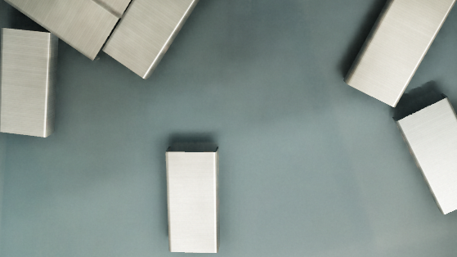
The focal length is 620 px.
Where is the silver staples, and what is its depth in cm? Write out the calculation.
Location: (199, 185)
Endpoints: (192, 151), (193, 251)
Apparent size = √((193 - 192)² + (251 - 151)²) = 100 px
True size ≈ 2.6 cm
Distance = focal length · true size / apparent size = 620 · 2.6 / 100 = 16.1 cm
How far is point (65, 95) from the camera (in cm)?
16.2
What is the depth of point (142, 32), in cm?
15.0
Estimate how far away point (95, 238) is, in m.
0.169
